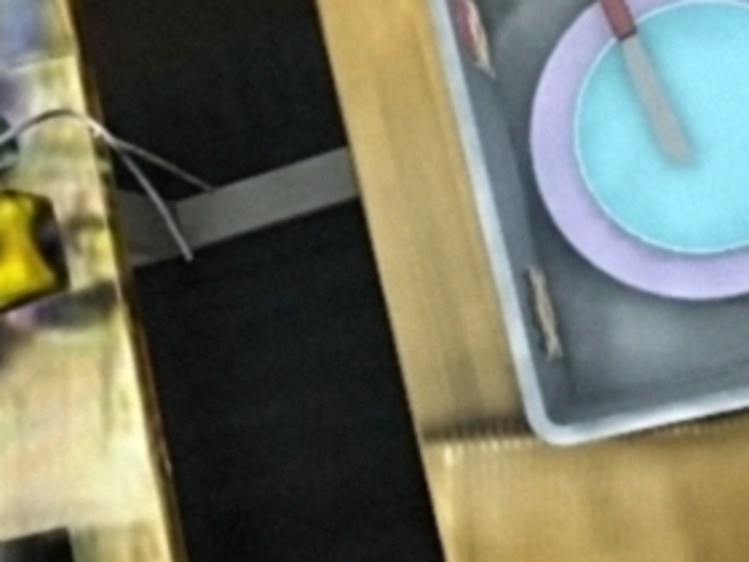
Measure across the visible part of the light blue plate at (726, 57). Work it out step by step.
Real span ≈ 17.9 cm
Edge pixels: (706, 0), (706, 251)
Apparent span = 251 - 0 = 251 px
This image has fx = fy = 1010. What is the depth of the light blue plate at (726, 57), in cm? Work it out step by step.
Distance = focal length · real span / apparent span = 1010 · 17.9 / 251 = 72.0 cm
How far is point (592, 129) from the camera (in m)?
0.74
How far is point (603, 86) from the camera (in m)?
0.74
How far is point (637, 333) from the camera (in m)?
0.73
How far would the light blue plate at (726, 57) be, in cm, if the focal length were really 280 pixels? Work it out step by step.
Distance = focal length · real span / apparent span = 280 · 17.9 / 251 = 20.0 cm
